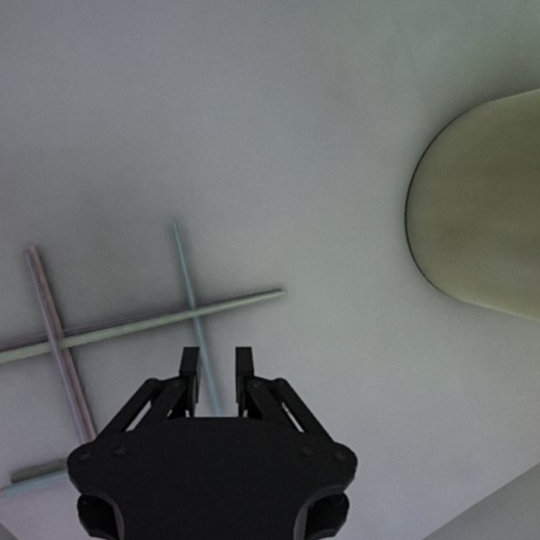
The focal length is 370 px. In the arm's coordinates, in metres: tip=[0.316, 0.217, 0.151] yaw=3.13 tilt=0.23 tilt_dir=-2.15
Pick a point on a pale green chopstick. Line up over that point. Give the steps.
Pale green chopstick: pixel (73, 341)
Going straight down, the gripper lands at: (205, 311)
Offset right in the image ≈ -0.096 m
Offset up in the image ≈ -0.018 m
Image right, in the arm's axes = (cos(yaw), sin(yaw)) = (cos(3.13), sin(3.13)) = (-1.000, 0.012)
Image up, in the arm's axes = (-sin(yaw), cos(yaw)) = (-0.012, -1.000)
Move = offset right × image right + offset up × image up = -0.096 × (-1.000, 0.012) + (-0.018) × (-0.012, -1.000) = (0.096, 0.017) m
Target = tip + move = (0.316, 0.217) + (0.096, 0.017) = (0.412, 0.234) m
Distance to move = √(0.096² + 0.017²) = 0.097 m
Already lined up (within 0.02 m)? 0.097 ≥ 0.02, so no
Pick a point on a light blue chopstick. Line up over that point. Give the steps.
Light blue chopstick: pixel (200, 332)
Going straight down, the gripper lands at: (205, 311)
Offset right in the image ≈ -0.004 m
Offset up in the image ≈ -0.018 m
Image right, in the arm's axes = (cos(yaw), sin(yaw)) = (cos(3.13), sin(3.13)) = (-1.000, 0.012)
Image up, in the arm's axes = (-sin(yaw), cos(yaw)) = (-0.012, -1.000)
Move = offset right × image right + offset up × image up = -0.004 × (-1.000, 0.012) + (-0.018) × (-0.012, -1.000) = (0.004, 0.018) m
Target = tip + move = (0.316, 0.217) + (0.004, 0.018) = (0.320, 0.235) m
Distance to move = √(0.004² + 0.018²) = 0.018 m
Already lined up (within 0.02 m)? 0.018 < 0.02, so yes
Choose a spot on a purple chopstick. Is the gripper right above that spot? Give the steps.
Purple chopstick: pixel (42, 309)
Going straight down, the gripper lands at: (205, 311)
Offset right in the image ≈ -0.112 m
Offset up in the image ≈ 0.008 m
Image right, in the arm's axes = (cos(yaw), sin(yaw)) = (cos(3.13), sin(3.13)) = (-1.000, 0.012)
Image up, in the arm's axes = (-sin(yaw), cos(yaw)) = (-0.012, -1.000)
Move = offset right × image right + offset up × image up = -0.112 × (-1.000, 0.012) + 0.008 × (-0.012, -1.000) = (0.112, -0.009) m
Target = tip + move = (0.316, 0.217) + (0.112, -0.009) = (0.428, 0.208) m
Distance to move = √(0.112² + (-0.009)²) = 0.112 m
Lined up (within 0.02 m)? 0.112 ≥ 0.02, so no
